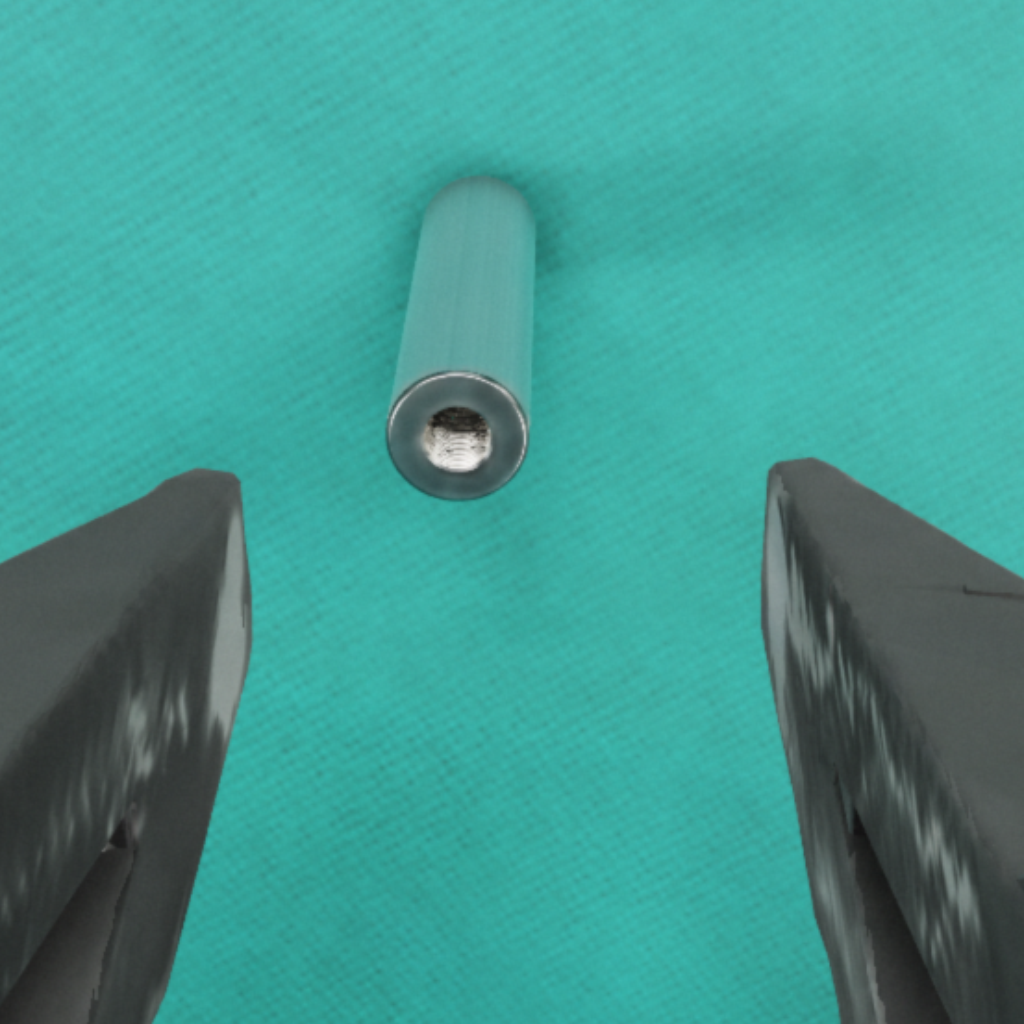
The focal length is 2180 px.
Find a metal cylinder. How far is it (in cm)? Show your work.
Pixel: (476, 263)
Endpoints: (401, 336), (531, 341)
Span in pixels = √((531 - 401)² + (341 - 336)²) = 130 px
Physical span ≈ 1.2 cm
Distance from the camera = focal length · physical span / span in pixels = 2180 · 1.2 / 130 = 20.1 cm
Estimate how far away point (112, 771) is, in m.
0.11
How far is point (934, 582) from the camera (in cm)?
11.4
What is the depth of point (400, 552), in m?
0.25
